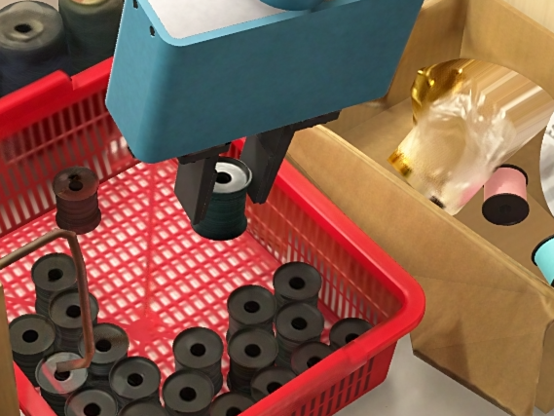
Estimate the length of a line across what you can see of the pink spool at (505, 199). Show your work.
Actual size ≈ 3.9 cm
Endpoints: (505, 163), (505, 225)
Size in the image = 225 − 163 = 62 px
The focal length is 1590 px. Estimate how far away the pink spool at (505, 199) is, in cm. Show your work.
Distance = focal length × actual size / size in the image = 1590 × 3.9 / 62 = 100.0 cm
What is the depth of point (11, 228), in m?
1.03
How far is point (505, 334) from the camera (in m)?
0.89
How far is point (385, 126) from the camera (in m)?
1.07
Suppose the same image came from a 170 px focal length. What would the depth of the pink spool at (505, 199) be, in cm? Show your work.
Distance = focal length × actual size / size in the image = 170 × 3.9 / 62 = 10.7 cm
